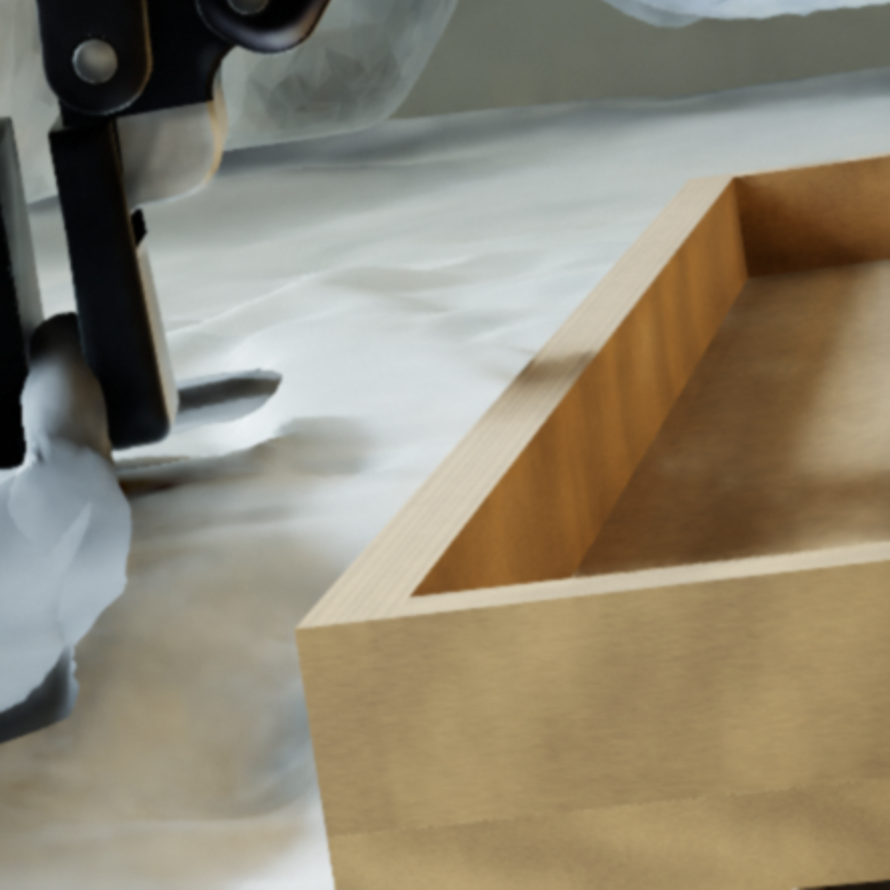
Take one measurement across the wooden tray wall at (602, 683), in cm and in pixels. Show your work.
True size ~ 1.8 cm
Edge pixels: (590, 576), (617, 807)
Size in pixels = sqrt((617 - 590)**2 + (807 - 576)**2) = 233 px
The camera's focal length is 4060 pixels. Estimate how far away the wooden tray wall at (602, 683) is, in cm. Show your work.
Depth = focal length * true size / size in pixels = 4060 * 1.8 / 233 = 31.4 cm
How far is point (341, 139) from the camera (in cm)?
152.1
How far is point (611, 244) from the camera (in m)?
0.927
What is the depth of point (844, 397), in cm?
52.1
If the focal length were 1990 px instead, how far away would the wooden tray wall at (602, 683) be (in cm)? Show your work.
Depth = focal length * true size / size in pixels = 1990 * 1.8 / 233 = 15.4 cm
